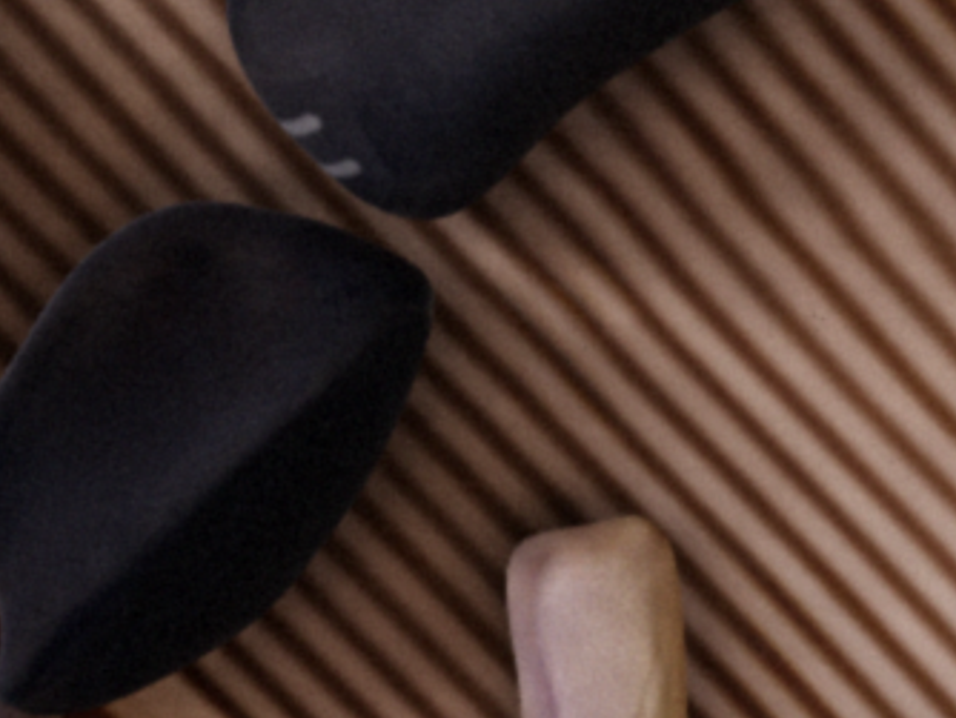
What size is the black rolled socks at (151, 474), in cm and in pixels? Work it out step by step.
Physical size ≈ 8.3 cm
Edges: (0, 697), (323, 222)
Size in pixels = √((323 - 0)² + (697 - 222)²) = 574 px
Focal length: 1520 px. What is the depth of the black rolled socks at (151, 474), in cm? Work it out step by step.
Distance = focal length · physical size / size in pixels = 1520 · 8.3 / 574 = 22.0 cm
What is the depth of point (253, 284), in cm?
20.9
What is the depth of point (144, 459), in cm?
20.9
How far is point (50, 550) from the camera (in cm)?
21.3
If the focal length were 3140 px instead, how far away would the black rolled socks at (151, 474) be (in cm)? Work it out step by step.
Distance = focal length · physical size / size in pixels = 3140 · 8.3 / 574 = 45.4 cm
